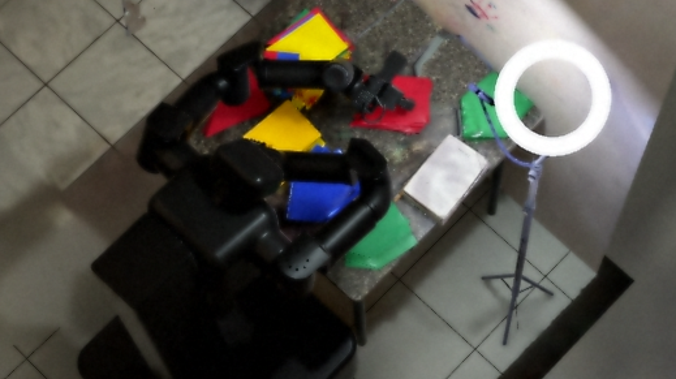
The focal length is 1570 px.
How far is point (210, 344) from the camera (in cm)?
403.5
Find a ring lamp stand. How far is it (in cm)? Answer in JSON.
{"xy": [515, 64], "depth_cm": 366.8}
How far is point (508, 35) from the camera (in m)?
4.016
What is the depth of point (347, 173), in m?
3.716
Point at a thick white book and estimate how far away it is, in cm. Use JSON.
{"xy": [463, 168], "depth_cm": 411.3}
